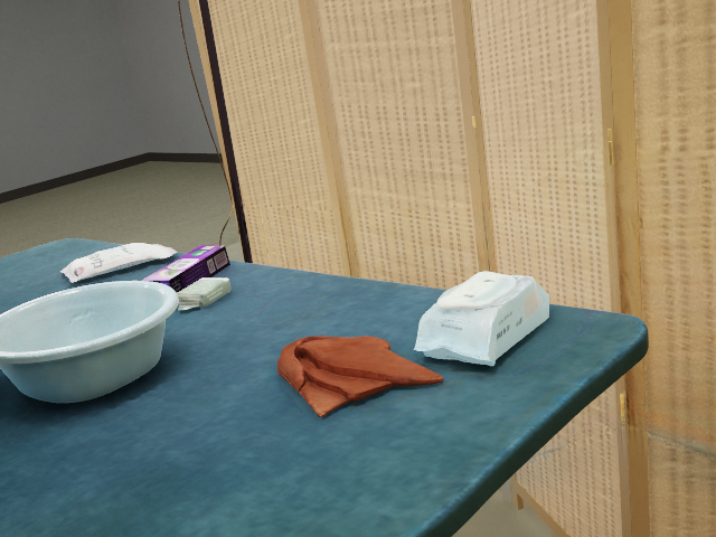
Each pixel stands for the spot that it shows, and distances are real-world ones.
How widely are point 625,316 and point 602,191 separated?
1.127 feet

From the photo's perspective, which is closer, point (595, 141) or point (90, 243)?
point (595, 141)

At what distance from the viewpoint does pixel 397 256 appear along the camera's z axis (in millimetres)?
2140

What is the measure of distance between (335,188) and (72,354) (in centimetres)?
130.0

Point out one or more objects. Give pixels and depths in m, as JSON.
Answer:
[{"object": "white soft package", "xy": [129, 255], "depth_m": 1.622}, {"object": "reddish-brown cloth", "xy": [336, 374], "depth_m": 1.016}, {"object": "small pale green packet", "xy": [212, 285], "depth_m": 1.383}, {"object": "wet wipes pack", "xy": [465, 332], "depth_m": 1.014}, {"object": "light blue basin", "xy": [122, 349], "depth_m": 1.068}]

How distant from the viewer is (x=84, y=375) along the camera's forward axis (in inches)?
41.43

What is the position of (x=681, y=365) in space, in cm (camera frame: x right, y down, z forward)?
(52.3, 15.6, 139.0)

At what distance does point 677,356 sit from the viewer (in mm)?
1388

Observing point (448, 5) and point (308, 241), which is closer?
point (448, 5)

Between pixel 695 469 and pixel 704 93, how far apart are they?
626 mm

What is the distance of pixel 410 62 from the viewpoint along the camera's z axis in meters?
1.90

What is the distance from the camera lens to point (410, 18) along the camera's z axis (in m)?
1.86

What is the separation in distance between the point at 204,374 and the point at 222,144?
154.4 cm

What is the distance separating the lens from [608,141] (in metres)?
1.33

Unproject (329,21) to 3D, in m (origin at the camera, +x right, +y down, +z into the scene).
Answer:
(-0.068, -0.592, 2.064)

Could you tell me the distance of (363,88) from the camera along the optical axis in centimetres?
204.6

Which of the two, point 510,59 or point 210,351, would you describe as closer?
point 210,351

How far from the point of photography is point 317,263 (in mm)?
2412
